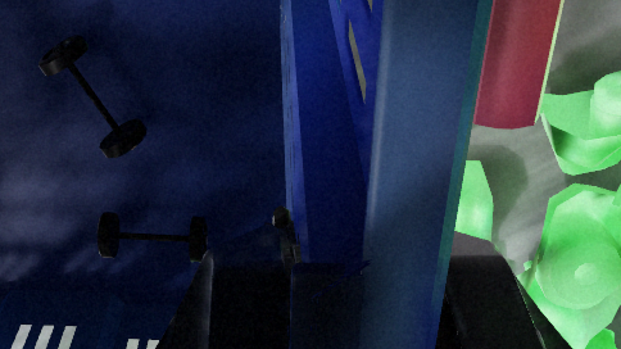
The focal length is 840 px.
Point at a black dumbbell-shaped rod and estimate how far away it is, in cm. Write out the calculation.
Position in the image: (105, 240)
Opposite edges: (97, 234), (207, 239)
Size in the image = sqrt((207 - 97)^2 + (239 - 234)^2) = 110 px
Physical size: about 2.9 cm
Distance from the camera = focal length * physical size / size in the image = 840 * 2.9 / 110 = 22.1 cm
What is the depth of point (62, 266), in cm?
24.3
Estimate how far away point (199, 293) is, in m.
0.078
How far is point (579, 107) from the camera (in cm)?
23.7
